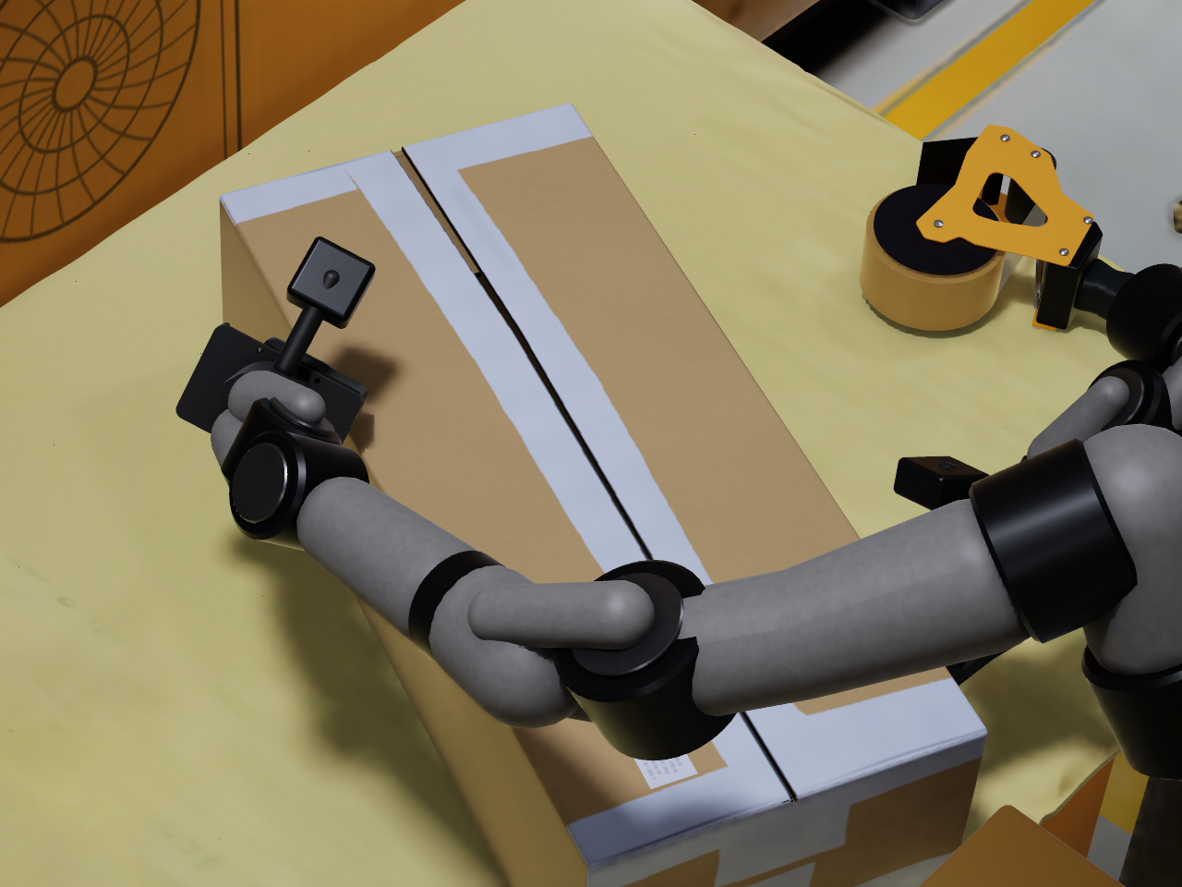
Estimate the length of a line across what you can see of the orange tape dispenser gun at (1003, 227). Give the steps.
True span ≈ 16.7 cm
Edges: (865, 227), (1099, 227)
Span in the image = 1099 - 865 = 234 px
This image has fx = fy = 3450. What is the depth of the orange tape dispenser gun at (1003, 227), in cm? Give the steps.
Depth = focal length · true span / span in the image = 3450 · 16.7 / 234 = 246.2 cm
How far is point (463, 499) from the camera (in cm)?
213.0
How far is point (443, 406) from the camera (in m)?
2.182
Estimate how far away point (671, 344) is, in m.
2.231
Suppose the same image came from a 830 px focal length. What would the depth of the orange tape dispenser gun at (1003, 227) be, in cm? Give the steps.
Depth = focal length · true span / span in the image = 830 · 16.7 / 234 = 59.2 cm
